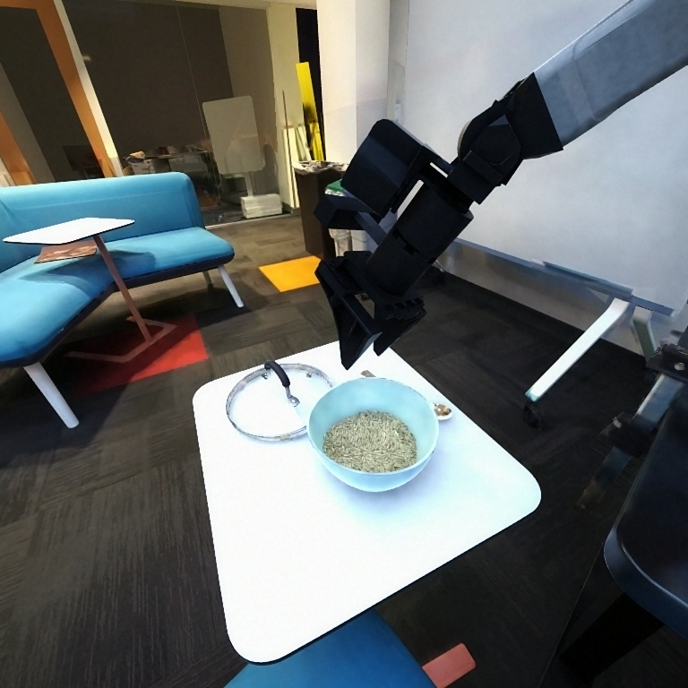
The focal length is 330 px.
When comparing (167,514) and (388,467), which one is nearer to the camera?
(388,467)

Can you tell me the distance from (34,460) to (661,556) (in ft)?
5.587

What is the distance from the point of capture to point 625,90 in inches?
8.81

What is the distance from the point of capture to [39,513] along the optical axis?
3.402ft

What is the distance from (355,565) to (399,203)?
13.74 inches

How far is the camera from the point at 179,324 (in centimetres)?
204.7

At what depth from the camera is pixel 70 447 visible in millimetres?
1258

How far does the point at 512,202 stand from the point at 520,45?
1.793ft

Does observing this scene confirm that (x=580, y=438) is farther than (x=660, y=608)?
Yes

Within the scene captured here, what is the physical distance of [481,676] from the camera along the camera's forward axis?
69.3cm

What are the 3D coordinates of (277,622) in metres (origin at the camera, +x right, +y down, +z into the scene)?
(-0.058, 0.242, 0.285)

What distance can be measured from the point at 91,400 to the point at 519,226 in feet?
6.717

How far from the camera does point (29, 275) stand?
156.4 centimetres

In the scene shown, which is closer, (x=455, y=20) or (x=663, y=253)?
(x=663, y=253)

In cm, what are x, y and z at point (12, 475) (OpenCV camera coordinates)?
(-117.6, 46.5, 116.2)

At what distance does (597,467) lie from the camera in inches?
43.27

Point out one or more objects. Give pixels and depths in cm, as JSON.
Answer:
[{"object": "light blue bowl", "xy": [417, 416], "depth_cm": 41.6}, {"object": "glass pot lid", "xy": [267, 395], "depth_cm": 49.0}]

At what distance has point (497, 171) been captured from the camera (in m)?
0.254
